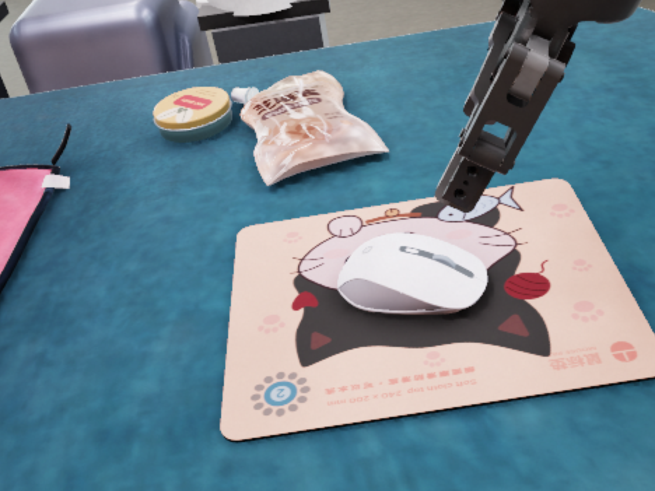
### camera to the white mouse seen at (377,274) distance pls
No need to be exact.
49 cm

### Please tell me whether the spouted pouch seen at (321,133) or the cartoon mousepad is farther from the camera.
the spouted pouch

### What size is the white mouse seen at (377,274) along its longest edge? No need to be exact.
10 cm

